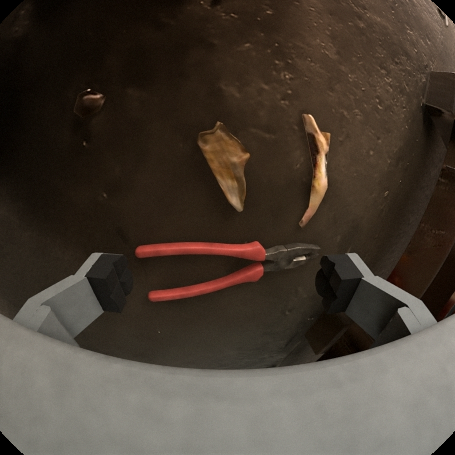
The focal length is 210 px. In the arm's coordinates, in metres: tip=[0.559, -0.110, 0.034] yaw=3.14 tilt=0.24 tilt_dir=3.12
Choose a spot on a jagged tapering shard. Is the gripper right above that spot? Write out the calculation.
Jagged tapering shard: pixel (232, 153)
Spot straight below the gripper: (194, 183)
Gap right in the picture: about 0.033 m
Gap up in the picture: about 0.027 m
Picture right, in the arm's axes = (cos(yaw), sin(yaw)) = (cos(3.14), sin(3.14)) = (-1.000, 0.002)
Picture up, in the arm's axes = (-sin(yaw), cos(yaw)) = (-0.002, -1.000)
Move = gap right * picture right + gap up * picture up = 0.033 * (-1.000, 0.002) + 0.027 * (-0.002, -1.000) = (-0.033, -0.027) m
Target = tip + move = (0.559, -0.110) + (-0.033, -0.027) = (0.526, -0.137) m
Distance to move = sqrt((-0.033)^2 + (-0.027)^2) = 0.043 m
Lined up (within 0.02 m)? 0.043 >= 0.02, so no
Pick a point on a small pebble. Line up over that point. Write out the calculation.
Small pebble: pixel (91, 104)
Spot straight below the gripper: (194, 183)
Gap right in the picture: about -0.084 m
Gap up in the picture: about 0.081 m
Picture right, in the arm's axes = (cos(yaw), sin(yaw)) = (cos(3.14), sin(3.14)) = (-1.000, 0.002)
Picture up, in the arm's axes = (-sin(yaw), cos(yaw)) = (-0.002, -1.000)
Move = gap right * picture right + gap up * picture up = -0.084 * (-1.000, 0.002) + 0.081 * (-0.002, -1.000) = (0.084, -0.081) m
Target = tip + move = (0.559, -0.110) + (0.084, -0.081) = (0.643, -0.191) m
Distance to move = sqrt(0.084^2 + (-0.081)^2) = 0.117 m
Already lined up (within 0.02 m)? 0.117 >= 0.02, so no
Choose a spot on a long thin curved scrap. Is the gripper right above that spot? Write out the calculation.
Long thin curved scrap: pixel (319, 161)
Spot straight below the gripper: (194, 183)
Gap right in the picture: about 0.126 m
Gap up in the picture: about 0.020 m
Picture right, in the arm's axes = (cos(yaw), sin(yaw)) = (cos(3.14), sin(3.14)) = (-1.000, 0.002)
Picture up, in the arm's axes = (-sin(yaw), cos(yaw)) = (-0.002, -1.000)
Move = gap right * picture right + gap up * picture up = 0.126 * (-1.000, 0.002) + 0.020 * (-0.002, -1.000) = (-0.126, -0.020) m
Target = tip + move = (0.559, -0.110) + (-0.126, -0.020) = (0.433, -0.130) m
Distance to move = sqrt((-0.126)^2 + (-0.020)^2) = 0.128 m
Lined up (within 0.02 m)? 0.128 >= 0.02, so no
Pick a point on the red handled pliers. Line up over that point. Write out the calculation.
Red handled pliers: pixel (280, 256)
Spot straight below the gripper: (194, 183)
Gap right in the picture: about 0.089 m
Gap up in the picture: about -0.087 m
Picture right, in the arm's axes = (cos(yaw), sin(yaw)) = (cos(3.14), sin(3.14)) = (-1.000, 0.002)
Picture up, in the arm's axes = (-sin(yaw), cos(yaw)) = (-0.002, -1.000)
Move = gap right * picture right + gap up * picture up = 0.089 * (-1.000, 0.002) + (-0.087) * (-0.002, -1.000) = (-0.089, 0.087) m
Target = tip + move = (0.559, -0.110) + (-0.089, 0.087) = (0.470, -0.023) m
Distance to move = sqrt((-0.089)^2 + 0.087^2) = 0.124 m
Already lined up (within 0.02 m)? 0.124 >= 0.02, so no
